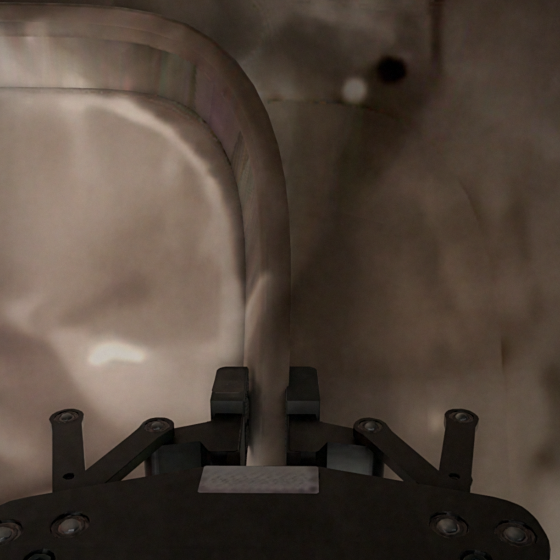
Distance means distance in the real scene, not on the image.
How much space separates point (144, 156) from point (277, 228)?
0.173 feet

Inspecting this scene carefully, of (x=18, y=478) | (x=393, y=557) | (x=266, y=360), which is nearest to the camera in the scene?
(x=393, y=557)

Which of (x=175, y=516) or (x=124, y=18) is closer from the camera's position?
(x=175, y=516)

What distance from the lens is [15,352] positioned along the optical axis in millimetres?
185

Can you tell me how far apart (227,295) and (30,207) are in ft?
0.200

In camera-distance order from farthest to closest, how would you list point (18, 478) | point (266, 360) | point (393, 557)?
point (18, 478), point (266, 360), point (393, 557)

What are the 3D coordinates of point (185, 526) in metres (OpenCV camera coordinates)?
(-0.015, 0.039, 0.108)

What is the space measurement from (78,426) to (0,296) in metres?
0.062

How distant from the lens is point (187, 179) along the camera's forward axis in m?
0.193

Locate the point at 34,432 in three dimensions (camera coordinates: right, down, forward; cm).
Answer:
(-6.6, 4.1, 18.2)

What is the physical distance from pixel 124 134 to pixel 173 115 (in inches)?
0.58

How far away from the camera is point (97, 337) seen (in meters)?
0.186

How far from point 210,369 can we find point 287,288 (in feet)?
0.124

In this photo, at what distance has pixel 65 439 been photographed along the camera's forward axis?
139mm

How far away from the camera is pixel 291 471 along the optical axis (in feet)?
0.400

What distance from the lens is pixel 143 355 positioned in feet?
0.609

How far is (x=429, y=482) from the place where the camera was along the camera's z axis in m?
0.125

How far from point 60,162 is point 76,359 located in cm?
5.6

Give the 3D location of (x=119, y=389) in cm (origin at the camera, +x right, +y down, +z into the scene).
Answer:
(-4.3, 3.0, 18.4)

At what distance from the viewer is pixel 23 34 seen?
0.571 ft

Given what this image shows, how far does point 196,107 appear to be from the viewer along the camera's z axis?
0.633ft

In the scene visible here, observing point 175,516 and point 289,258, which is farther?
point 289,258

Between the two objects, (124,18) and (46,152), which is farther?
(46,152)
